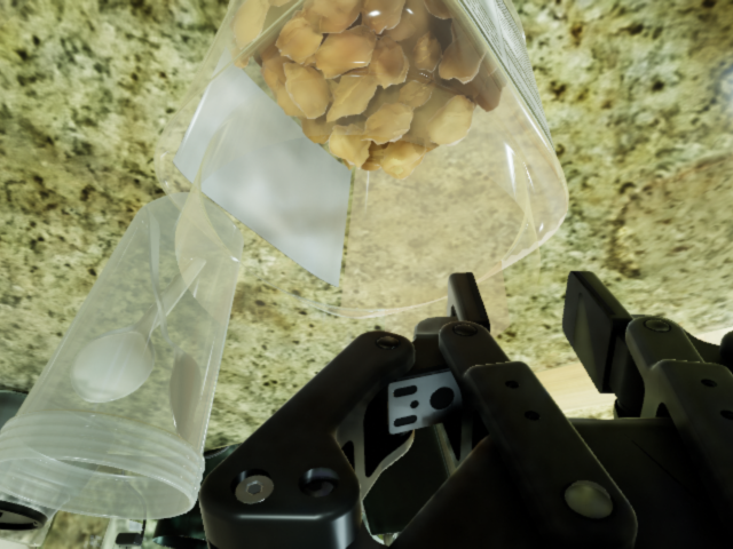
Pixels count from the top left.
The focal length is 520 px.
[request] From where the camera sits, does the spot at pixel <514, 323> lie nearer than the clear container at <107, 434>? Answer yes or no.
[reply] no
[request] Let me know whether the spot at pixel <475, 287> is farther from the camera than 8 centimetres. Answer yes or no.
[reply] yes
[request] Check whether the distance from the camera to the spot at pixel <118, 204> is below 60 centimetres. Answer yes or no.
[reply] yes
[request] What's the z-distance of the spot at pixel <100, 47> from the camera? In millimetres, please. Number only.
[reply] 287
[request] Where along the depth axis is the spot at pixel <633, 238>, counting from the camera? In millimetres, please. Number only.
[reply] 374
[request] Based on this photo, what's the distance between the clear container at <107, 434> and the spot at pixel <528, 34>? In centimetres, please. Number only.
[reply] 28.1
